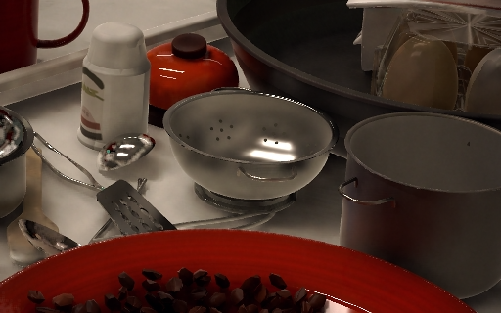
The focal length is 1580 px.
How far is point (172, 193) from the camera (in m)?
0.890
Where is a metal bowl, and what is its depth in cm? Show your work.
Pixel: (252, 139)
Edges: (169, 138), (323, 165)
Size in pixels = sqrt((323 - 169)^2 + (165 - 138)^2) = 156 px
Actual size ≈ 8.6 cm
Depth = focal length * actual size / size in pixels = 1580 * 8.6 / 156 = 87.1 cm
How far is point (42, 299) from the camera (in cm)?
72.5
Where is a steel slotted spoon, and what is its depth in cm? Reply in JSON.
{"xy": [66, 243], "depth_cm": 81.9}
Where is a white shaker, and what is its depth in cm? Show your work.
Pixel: (104, 97)
Edges: (82, 86), (149, 87)
Size in pixels = sqrt((149 - 82)^2 + (87 - 86)^2) = 67 px
Actual size ≈ 3.9 cm
Depth = focal length * actual size / size in pixels = 1580 * 3.9 / 67 = 92.0 cm
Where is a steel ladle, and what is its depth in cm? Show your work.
Pixel: (119, 152)
Edges: (96, 163), (150, 136)
Size in pixels = sqrt((150 - 96)^2 + (163 - 136)^2) = 60 px
Actual size ≈ 3.5 cm
Depth = focal length * actual size / size in pixels = 1580 * 3.5 / 60 = 92.2 cm
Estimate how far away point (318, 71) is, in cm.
105.8
